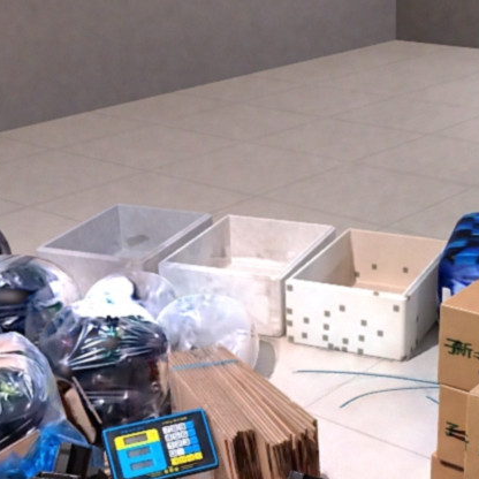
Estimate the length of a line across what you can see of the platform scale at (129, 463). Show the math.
Physical size ≈ 23.6 cm
Edges: (111, 475), (215, 450)
Size in pixels = √((215 - 111)² + (475 - 450)²) = 107 px
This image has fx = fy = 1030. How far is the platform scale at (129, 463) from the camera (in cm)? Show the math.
Distance from the camera = focal length × physical size / size in pixels = 1030 × 23.6 / 107 = 227.2 cm
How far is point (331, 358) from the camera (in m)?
3.49
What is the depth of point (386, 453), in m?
2.93
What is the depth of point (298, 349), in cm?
355.8
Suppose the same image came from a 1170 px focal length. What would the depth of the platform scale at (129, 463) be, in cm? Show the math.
Distance from the camera = focal length × physical size / size in pixels = 1170 × 23.6 / 107 = 258.1 cm
